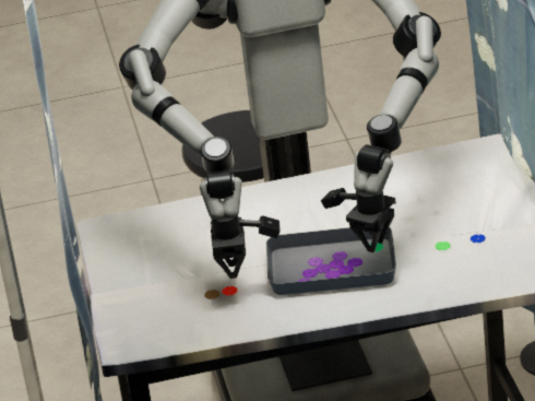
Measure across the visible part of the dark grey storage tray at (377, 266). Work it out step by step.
True span: about 27.0 cm
Edge pixels: (267, 266), (395, 253)
Span in pixels = sqrt((395 - 267)^2 + (266 - 253)^2) = 129 px
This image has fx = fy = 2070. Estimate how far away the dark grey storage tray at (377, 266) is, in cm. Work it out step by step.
Distance from the camera = focal length * true span / span in pixels = 2070 * 27.0 / 129 = 433.3 cm
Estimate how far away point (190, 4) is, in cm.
442.0
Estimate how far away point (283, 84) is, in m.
4.66
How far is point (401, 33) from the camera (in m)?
4.39
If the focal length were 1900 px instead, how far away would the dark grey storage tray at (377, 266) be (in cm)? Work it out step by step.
Distance from the camera = focal length * true span / span in pixels = 1900 * 27.0 / 129 = 397.7 cm
